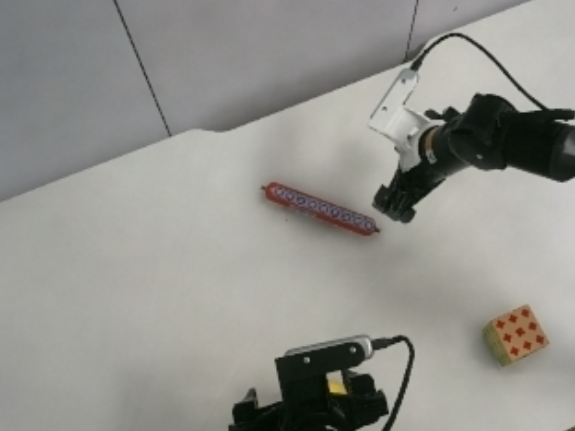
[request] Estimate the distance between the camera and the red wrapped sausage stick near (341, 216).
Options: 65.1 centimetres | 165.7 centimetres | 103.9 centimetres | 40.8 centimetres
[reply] 103.9 centimetres
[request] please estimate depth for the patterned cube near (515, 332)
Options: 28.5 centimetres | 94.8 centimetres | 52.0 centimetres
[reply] 94.8 centimetres
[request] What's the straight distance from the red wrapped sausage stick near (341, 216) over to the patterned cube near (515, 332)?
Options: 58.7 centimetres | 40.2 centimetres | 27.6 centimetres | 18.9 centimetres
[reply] 27.6 centimetres
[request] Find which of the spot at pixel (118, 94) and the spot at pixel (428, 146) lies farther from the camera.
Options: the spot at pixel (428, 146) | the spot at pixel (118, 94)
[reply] the spot at pixel (118, 94)
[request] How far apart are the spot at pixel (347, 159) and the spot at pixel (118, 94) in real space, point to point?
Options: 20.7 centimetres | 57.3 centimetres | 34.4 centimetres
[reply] 34.4 centimetres
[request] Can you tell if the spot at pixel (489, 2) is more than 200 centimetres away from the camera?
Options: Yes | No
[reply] No
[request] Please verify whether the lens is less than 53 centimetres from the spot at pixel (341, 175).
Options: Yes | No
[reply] No
